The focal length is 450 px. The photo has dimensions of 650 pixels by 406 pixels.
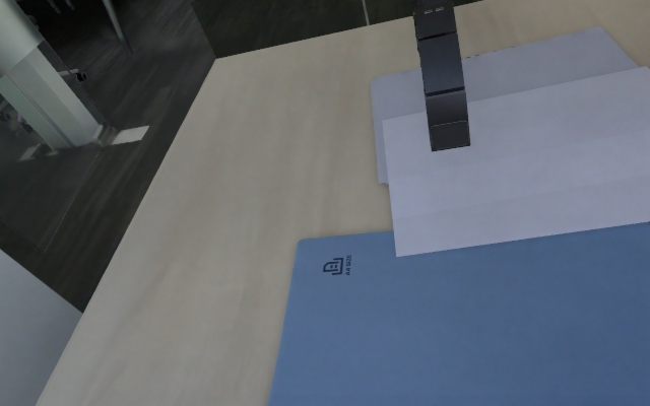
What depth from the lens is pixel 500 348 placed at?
0.333 meters

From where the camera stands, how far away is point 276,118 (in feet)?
2.100

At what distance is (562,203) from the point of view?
0.405 m

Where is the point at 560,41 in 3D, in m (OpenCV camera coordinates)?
(0.302, -0.208, 0.574)

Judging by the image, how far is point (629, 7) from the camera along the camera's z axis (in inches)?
23.36

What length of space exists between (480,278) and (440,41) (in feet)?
0.651

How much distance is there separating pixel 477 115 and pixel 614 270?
0.232m

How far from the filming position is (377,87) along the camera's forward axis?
614 mm

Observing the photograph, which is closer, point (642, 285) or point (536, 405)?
point (536, 405)

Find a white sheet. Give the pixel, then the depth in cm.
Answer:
(578, 53), 54.7 cm

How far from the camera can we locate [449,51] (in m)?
0.284

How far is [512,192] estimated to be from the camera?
429mm

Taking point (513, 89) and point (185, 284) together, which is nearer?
point (185, 284)

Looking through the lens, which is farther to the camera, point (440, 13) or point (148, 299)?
point (148, 299)

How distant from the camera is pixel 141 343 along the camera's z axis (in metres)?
0.430

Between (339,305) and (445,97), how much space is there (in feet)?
0.659

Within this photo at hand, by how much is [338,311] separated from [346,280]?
3.1 centimetres

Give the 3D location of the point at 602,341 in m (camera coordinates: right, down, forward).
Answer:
(0.197, 0.098, 0.317)
